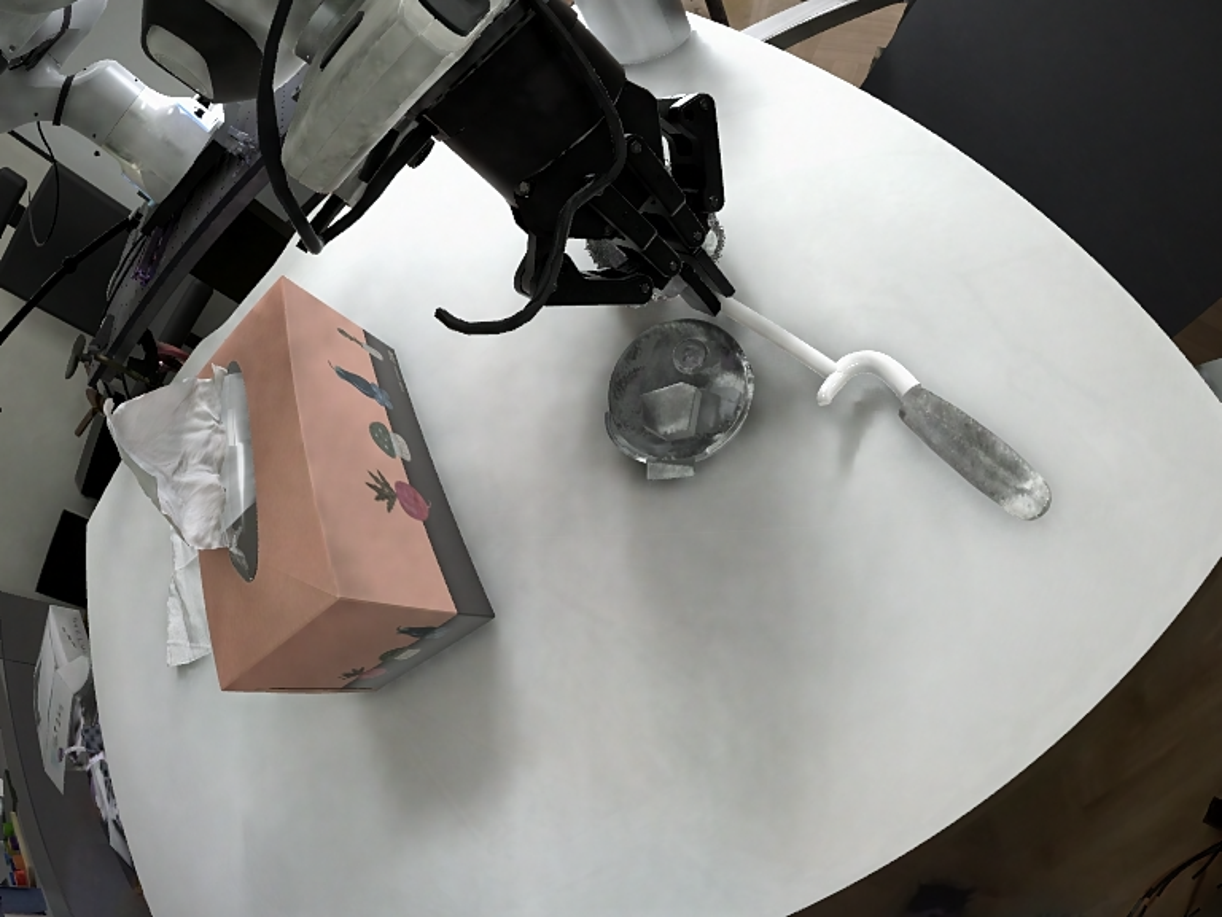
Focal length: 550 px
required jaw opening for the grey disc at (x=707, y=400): 8.6 cm
